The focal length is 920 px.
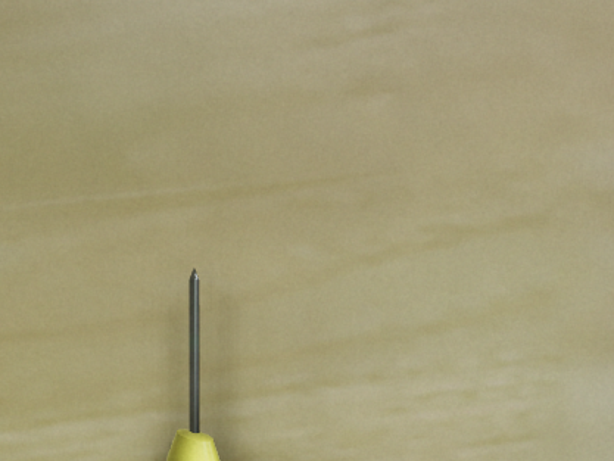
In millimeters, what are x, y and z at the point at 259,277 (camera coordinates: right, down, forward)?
(-8, 8, 159)

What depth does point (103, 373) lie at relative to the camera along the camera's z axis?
0.497 ft

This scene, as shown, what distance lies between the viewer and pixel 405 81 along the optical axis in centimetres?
16.8

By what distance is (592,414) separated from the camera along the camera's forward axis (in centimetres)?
17.2

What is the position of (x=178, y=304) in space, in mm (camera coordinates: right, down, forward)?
(-22, 13, 156)

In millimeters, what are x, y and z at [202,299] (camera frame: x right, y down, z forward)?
(-18, 12, 157)

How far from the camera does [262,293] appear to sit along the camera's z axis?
0.523ft

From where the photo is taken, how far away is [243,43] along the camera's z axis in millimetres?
162

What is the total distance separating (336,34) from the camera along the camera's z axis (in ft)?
0.545

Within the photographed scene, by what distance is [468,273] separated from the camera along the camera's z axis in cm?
16.9

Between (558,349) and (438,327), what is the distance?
22 millimetres

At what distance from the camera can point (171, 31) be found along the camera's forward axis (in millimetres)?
159

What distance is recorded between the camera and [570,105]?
0.176 meters

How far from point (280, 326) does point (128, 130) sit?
4.3cm
